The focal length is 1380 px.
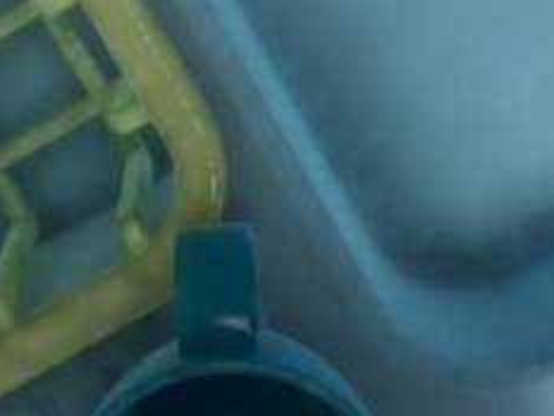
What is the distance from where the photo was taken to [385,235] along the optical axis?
32.6cm

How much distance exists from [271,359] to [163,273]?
0.041 meters

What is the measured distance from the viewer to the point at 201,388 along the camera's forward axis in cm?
26.7

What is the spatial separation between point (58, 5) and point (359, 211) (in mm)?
98

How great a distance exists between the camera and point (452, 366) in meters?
0.274

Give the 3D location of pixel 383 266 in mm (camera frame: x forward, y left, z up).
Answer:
(310, -24, -13)

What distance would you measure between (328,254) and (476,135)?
7.3cm

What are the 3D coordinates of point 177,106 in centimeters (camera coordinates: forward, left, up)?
(25.1, 1.8, 1.8)

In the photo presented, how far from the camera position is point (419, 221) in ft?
1.076

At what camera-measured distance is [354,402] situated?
0.229m

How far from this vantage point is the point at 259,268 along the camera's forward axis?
0.267m

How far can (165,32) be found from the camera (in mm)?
256

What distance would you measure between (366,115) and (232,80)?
0.229 feet

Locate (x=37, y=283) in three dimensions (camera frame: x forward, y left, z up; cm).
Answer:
(28.5, 5.0, -1.6)

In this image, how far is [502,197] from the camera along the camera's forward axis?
12.89 inches

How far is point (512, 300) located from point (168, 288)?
8.9 cm

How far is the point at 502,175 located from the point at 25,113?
0.112 meters

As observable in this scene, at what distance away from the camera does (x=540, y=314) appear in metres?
0.296
